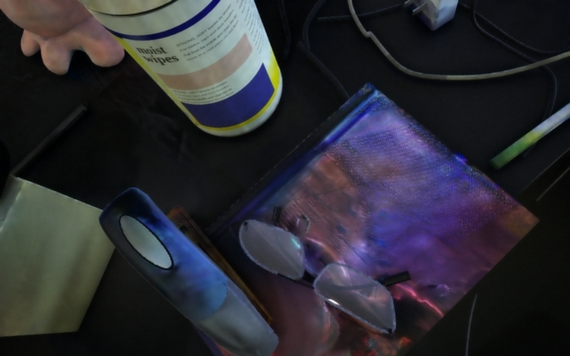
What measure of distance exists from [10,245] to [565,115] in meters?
0.453

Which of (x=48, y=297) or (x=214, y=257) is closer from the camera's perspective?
(x=214, y=257)

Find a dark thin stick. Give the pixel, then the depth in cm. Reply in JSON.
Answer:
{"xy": [26, 163], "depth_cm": 44.4}

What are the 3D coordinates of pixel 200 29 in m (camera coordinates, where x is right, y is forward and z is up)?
(-0.056, 0.263, 0.098)

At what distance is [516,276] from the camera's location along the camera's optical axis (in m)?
0.968

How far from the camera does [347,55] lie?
1.361ft

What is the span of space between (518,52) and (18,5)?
1.631 ft

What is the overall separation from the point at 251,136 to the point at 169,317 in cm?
18.9

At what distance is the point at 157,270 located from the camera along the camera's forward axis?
247 mm

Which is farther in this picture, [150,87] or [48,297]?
[150,87]

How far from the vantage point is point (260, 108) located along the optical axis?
0.379 m

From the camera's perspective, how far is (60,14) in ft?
1.402

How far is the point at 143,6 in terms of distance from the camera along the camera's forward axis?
232mm

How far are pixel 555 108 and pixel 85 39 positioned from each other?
0.487 meters

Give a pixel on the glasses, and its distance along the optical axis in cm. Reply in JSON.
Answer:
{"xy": [337, 276], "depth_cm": 28.3}

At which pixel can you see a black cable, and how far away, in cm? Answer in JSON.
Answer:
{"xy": [473, 24], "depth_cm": 35.0}

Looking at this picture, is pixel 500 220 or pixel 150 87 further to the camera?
pixel 150 87

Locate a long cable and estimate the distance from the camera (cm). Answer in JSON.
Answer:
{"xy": [483, 76], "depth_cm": 36.9}

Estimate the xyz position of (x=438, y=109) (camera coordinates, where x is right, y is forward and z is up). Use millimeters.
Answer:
(146, 377, 65)

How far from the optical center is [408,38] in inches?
16.02

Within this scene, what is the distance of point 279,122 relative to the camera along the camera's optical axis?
0.406 metres
